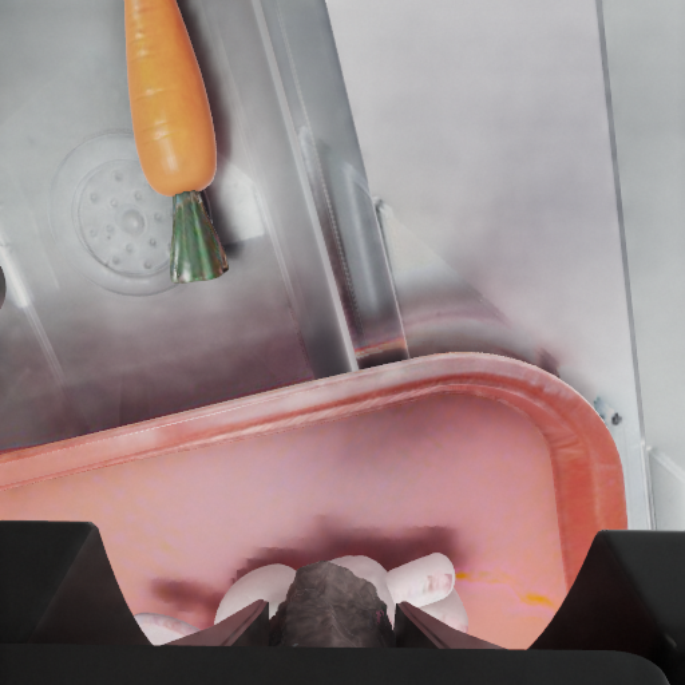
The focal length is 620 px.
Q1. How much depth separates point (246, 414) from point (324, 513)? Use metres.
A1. Depth difference is 0.030 metres.

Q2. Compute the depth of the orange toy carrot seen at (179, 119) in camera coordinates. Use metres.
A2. Roughly 0.208 metres.

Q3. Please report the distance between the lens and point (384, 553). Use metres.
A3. It's 0.224 metres away.

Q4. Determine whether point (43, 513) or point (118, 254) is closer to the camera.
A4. point (43, 513)

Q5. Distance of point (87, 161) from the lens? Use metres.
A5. It's 0.236 metres away.

